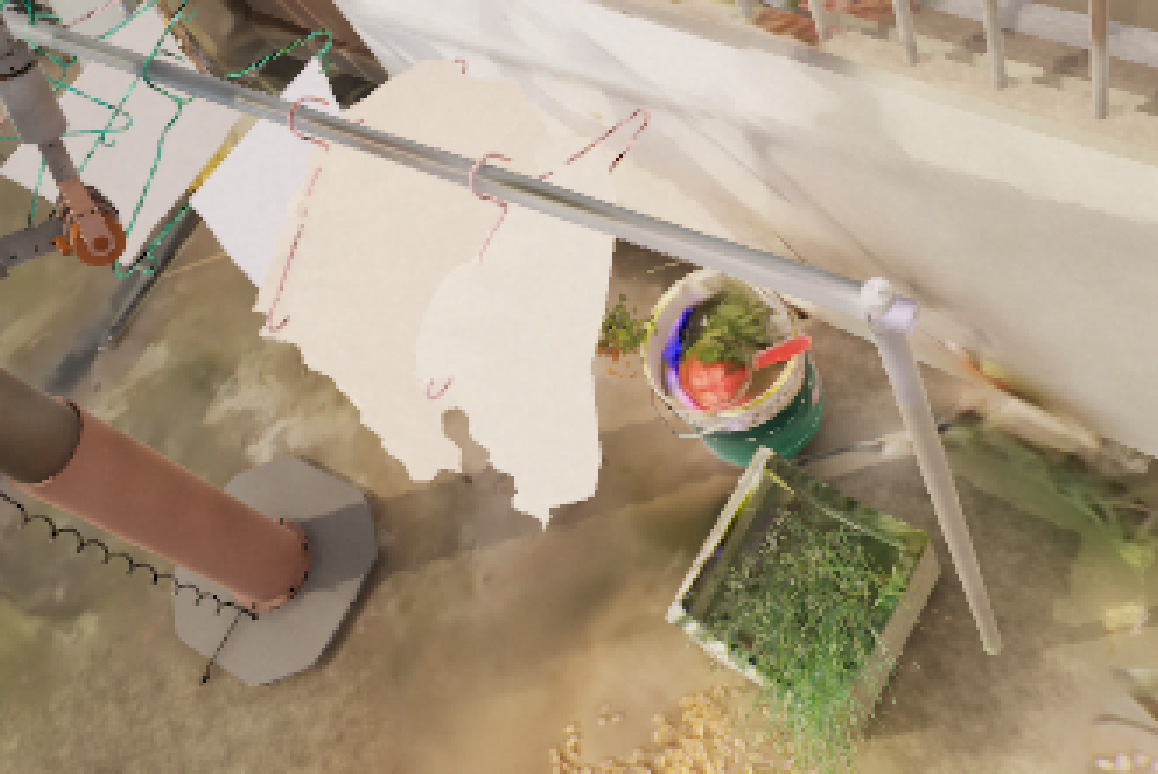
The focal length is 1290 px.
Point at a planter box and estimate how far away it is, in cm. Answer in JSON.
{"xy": [823, 628], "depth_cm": 224.8}
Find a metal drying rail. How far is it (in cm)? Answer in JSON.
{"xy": [551, 201], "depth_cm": 136.0}
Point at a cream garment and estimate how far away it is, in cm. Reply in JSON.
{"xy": [530, 372], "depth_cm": 155.4}
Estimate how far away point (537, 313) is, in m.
1.50
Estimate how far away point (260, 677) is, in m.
2.84
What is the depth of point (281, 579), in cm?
288.0
